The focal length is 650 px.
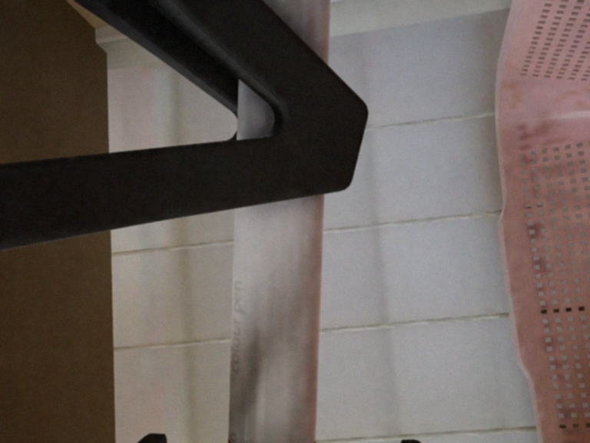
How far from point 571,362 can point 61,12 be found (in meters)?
0.36

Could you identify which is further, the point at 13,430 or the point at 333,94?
the point at 13,430

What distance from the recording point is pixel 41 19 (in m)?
0.37

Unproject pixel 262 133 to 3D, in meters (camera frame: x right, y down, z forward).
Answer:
(-0.005, -0.014, 0.104)

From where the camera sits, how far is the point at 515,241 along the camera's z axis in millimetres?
386

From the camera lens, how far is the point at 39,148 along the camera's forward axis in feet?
1.16

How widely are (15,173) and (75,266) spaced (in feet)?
1.05

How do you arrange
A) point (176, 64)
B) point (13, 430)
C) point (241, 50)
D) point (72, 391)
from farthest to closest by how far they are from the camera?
point (72, 391) > point (13, 430) > point (176, 64) > point (241, 50)

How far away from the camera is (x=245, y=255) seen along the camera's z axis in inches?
4.19

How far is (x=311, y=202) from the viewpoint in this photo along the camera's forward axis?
0.348ft

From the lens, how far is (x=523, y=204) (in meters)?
0.39

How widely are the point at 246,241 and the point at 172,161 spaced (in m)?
0.02

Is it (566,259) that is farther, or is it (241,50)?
(566,259)

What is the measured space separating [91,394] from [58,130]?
154 millimetres

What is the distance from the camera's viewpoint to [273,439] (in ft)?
0.35

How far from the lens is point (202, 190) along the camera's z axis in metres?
0.09

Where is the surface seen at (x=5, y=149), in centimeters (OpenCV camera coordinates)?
(-14.4, -3.6, 32.4)

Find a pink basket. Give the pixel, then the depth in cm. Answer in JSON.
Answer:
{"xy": [548, 116], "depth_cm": 38.6}
